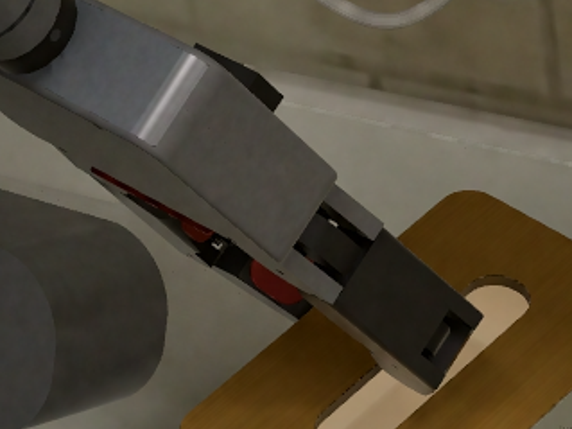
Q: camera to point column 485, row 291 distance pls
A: It's 1.69 m away.
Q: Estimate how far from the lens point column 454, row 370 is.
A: 1.70 m or so.
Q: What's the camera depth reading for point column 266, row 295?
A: Its depth is about 1.59 m.
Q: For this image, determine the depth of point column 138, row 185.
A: 1.45 m or so.
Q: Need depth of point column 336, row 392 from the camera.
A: It's 1.55 m away.
